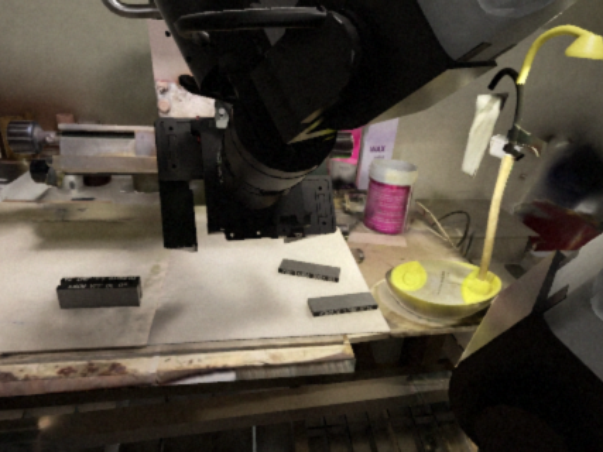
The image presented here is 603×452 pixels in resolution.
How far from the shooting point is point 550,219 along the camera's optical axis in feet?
3.710

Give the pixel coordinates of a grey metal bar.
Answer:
(335, 308)

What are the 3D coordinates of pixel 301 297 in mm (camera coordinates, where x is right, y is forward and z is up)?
(0, 430, -75)

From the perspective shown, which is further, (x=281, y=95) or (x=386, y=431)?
(x=386, y=431)

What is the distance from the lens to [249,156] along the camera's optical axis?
0.684 feet

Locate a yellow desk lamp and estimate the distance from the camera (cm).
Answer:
(448, 300), 59.6 cm

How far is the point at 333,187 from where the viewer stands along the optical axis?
1.043 m

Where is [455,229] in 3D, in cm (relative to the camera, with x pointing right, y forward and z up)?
(37.6, 98.0, -0.9)

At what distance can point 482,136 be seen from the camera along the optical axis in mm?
620

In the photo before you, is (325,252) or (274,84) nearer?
(274,84)

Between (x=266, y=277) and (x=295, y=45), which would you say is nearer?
(x=295, y=45)

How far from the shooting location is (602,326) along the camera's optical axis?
0.131m

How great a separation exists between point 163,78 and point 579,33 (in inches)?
18.32

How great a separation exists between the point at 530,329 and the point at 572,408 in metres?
0.033

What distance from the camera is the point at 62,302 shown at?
38.7cm

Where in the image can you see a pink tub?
(391,177)

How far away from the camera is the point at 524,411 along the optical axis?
143mm

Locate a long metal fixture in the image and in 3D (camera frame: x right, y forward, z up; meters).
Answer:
[86,146], at (-0.217, 0.419, 0.081)

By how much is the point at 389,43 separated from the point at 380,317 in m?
0.312

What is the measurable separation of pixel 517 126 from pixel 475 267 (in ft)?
0.804

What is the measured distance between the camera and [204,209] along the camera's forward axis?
605mm
